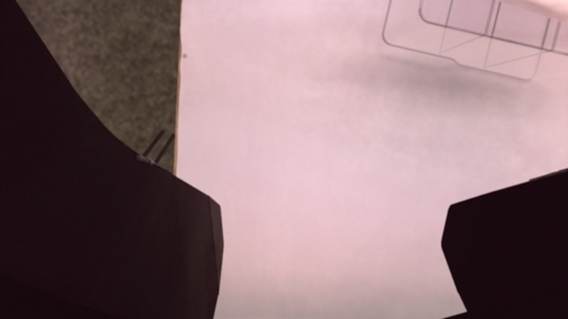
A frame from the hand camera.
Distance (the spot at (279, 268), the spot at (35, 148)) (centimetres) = 39.1
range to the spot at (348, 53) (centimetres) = 40.2
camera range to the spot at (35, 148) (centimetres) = 3.4
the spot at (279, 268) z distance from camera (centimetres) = 41.5
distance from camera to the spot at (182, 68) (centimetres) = 39.9
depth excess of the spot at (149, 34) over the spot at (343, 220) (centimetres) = 58.8
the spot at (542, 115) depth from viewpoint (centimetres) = 41.1
